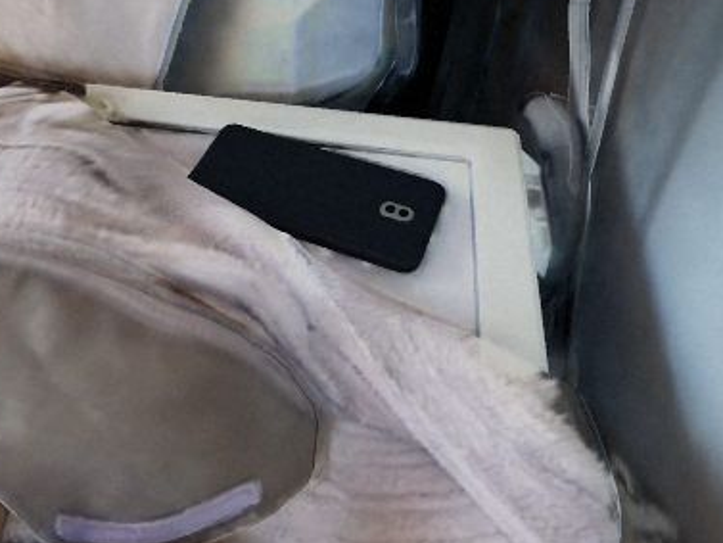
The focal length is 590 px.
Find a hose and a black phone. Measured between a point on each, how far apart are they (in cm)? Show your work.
Hose: at (578, 64), depth ≈ 40.1 cm
Black phone: at (311, 194), depth ≈ 35.5 cm
Gap in the image plane ≈ 20.5 cm
Depth gap = 40.1 - 35.5 = 4.6 cm
Distance = √(gap in the image plane² + depth gap²) = √(20.5² + 4.6²) = 21.0 cm
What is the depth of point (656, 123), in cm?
38.4
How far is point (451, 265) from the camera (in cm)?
33.5
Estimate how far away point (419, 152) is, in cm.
38.4
